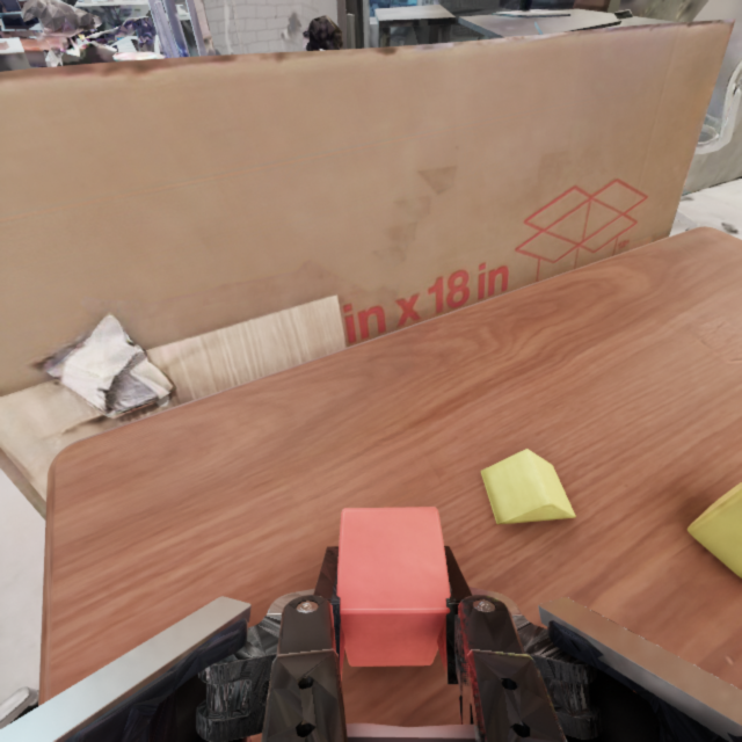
1. Straight-line distance, gripper fingertips to the yellow triangular block near (529, 500), in millimeters? Digits only.
87
2. Could you tell me the side and height adjustment to line the gripper up with the crumpled tape wad, in millimeters?
left by 155 / up by 73
3. How far does the hand have to reach forward to get level with the crumpled tape wad, in millimeters? Digits only.
95
